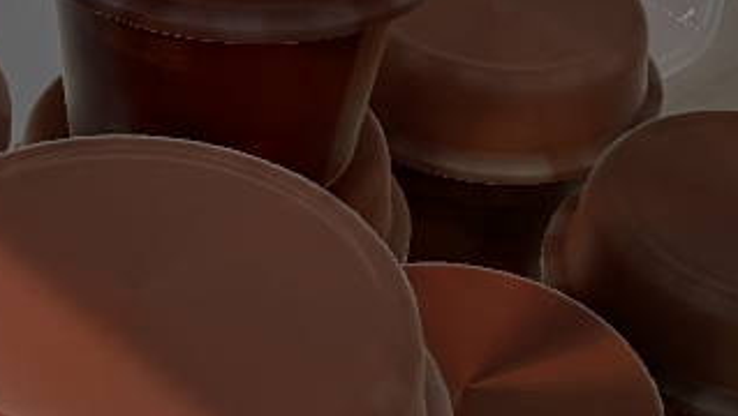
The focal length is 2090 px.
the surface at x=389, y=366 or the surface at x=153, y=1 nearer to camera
The surface at x=389, y=366 is nearer.
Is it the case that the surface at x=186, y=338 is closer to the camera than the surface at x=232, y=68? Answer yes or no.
yes
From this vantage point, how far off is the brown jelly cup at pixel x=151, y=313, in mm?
182 mm, roughly.
